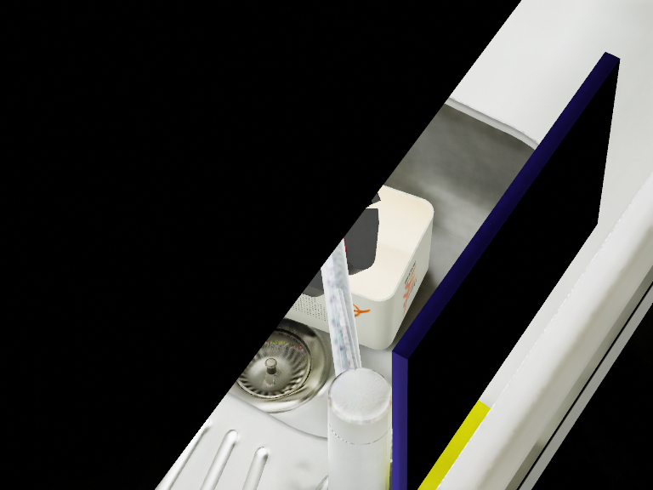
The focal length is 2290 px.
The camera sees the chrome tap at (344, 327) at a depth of one hundred eighty-two centimetres.
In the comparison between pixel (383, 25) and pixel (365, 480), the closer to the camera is pixel (383, 25).
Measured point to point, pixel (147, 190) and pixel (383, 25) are twenty centimetres apart.
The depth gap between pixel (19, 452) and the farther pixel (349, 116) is seventeen centimetres.
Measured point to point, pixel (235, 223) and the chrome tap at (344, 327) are seventy-eight centimetres apart.
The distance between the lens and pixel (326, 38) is one hundred four centimetres.
